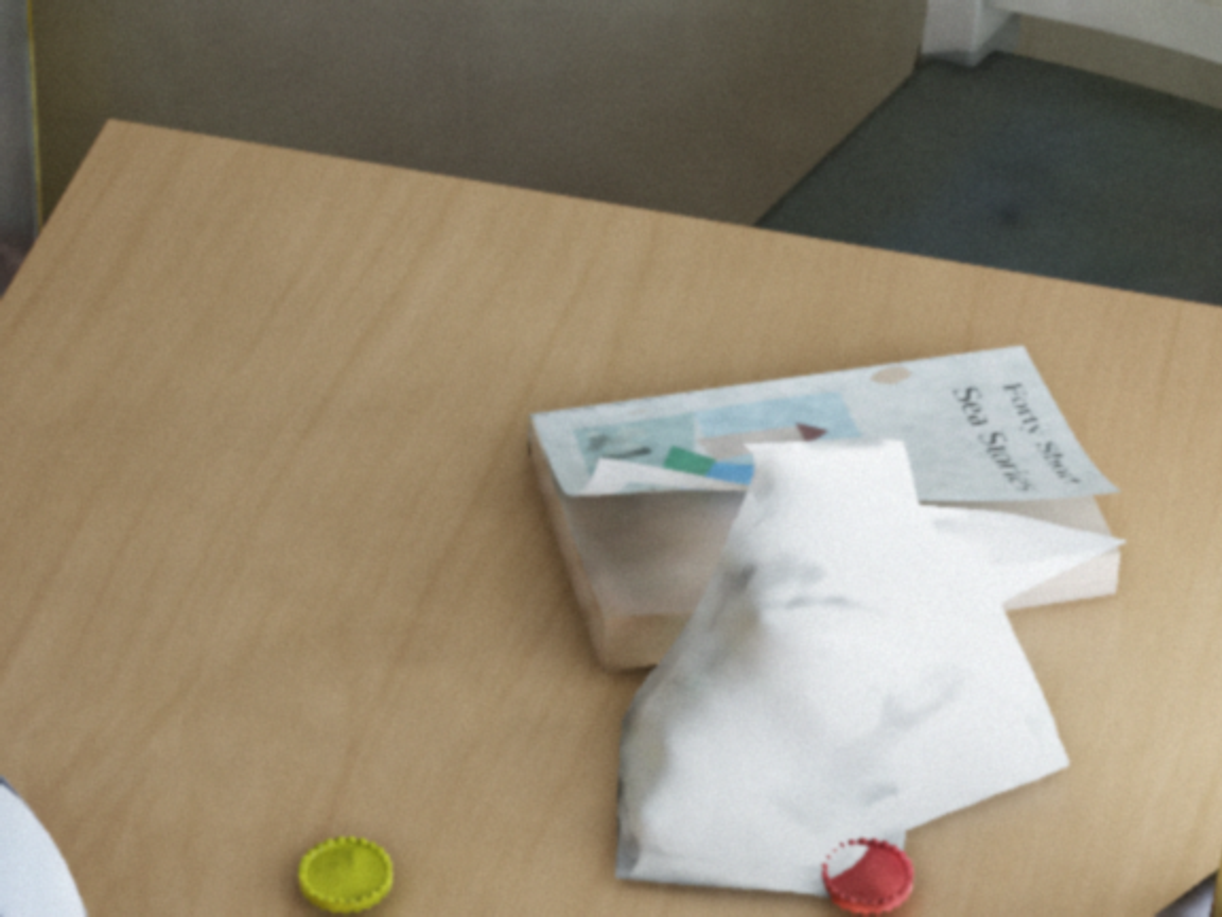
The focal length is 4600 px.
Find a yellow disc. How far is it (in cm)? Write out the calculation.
Position in the image: (365, 881)
Edges: (299, 874), (392, 874)
Size in the image = 392 - 299 = 93 px
Physical size ≈ 3.2 cm
Distance = focal length * physical size / size in the image = 4600 * 3.2 / 93 = 158.3 cm
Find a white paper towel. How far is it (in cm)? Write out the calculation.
Position in the image: (936, 701)
Edges: (675, 639), (1056, 733)
Size in the image = sqrt((1056 - 675)^2 + (733 - 639)^2) = 392 px
Physical size ≈ 14.1 cm
Distance = focal length * physical size / size in the image = 4600 * 14.1 / 392 = 165.5 cm
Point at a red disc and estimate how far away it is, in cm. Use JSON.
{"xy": [868, 888], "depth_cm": 160.0}
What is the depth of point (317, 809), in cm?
162.6
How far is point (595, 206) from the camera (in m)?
1.900
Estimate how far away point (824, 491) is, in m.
1.658
